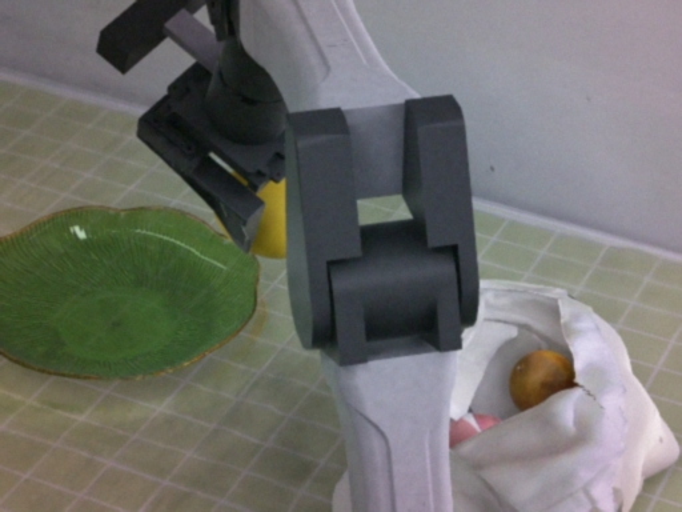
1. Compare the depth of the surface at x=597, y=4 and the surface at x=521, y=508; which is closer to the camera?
the surface at x=521, y=508
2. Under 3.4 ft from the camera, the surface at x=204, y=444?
no
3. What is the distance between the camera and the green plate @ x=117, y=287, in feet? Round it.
6 ft
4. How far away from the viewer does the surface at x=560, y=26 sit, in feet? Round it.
6 ft
